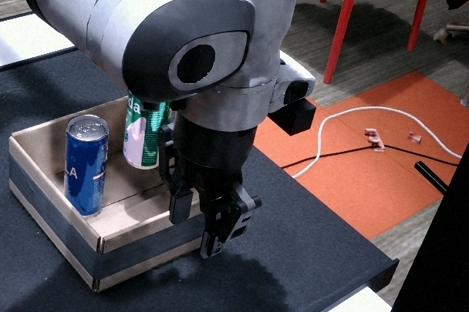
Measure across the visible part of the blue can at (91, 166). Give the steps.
Actual size ≈ 5.2 cm
Edge pixels: (64, 165), (106, 167)
Apparent size = √((106 − 64)² + (167 − 165)²) = 42 px
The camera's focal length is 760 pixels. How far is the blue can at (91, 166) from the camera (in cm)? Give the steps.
Depth = focal length × actual size / apparent size = 760 × 5.2 / 42 = 94.1 cm
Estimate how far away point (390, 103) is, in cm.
259.8
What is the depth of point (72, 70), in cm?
126.1
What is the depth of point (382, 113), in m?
2.543
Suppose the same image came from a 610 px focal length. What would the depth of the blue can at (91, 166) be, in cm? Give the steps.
Depth = focal length × actual size / apparent size = 610 × 5.2 / 42 = 75.5 cm
